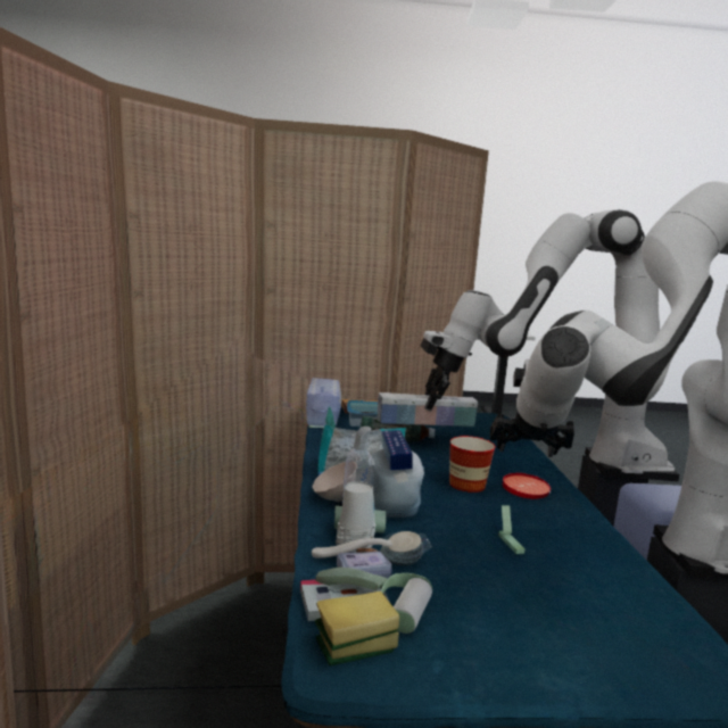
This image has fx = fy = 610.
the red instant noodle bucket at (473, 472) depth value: 1.48 m.
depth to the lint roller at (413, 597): 0.98 m.
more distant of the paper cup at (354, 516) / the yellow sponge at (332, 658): The paper cup.
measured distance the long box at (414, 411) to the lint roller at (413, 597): 0.74 m.
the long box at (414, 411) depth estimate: 1.68 m.
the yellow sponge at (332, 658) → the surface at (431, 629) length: 0.18 m.
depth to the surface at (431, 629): 0.97 m.
